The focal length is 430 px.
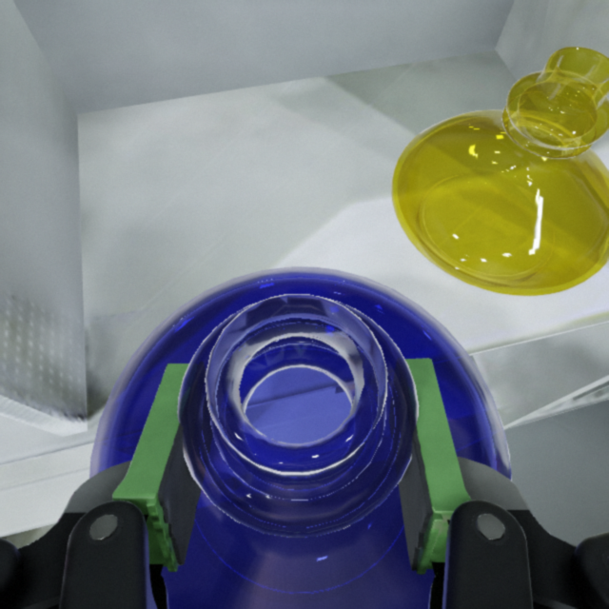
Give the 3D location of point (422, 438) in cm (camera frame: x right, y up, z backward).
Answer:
(2.4, -2.7, -8.8)

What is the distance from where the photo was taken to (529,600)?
0.202 ft

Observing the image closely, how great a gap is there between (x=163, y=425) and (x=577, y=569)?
0.077 m

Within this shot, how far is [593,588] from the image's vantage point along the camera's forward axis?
2.51 inches

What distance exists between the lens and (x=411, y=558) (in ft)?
0.290

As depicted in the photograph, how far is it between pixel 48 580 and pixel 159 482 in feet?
0.069

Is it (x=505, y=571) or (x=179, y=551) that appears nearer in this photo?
(x=505, y=571)

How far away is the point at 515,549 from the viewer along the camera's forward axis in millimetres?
67

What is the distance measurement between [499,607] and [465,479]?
2.6 centimetres

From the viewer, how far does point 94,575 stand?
64 mm

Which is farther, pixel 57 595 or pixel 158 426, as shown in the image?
pixel 158 426

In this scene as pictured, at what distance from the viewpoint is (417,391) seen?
9.9cm

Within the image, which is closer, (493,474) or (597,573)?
(597,573)

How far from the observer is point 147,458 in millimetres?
83

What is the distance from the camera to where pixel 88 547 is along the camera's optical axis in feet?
0.223

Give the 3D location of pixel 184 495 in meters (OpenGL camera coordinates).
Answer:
(-0.025, -0.039, -0.089)
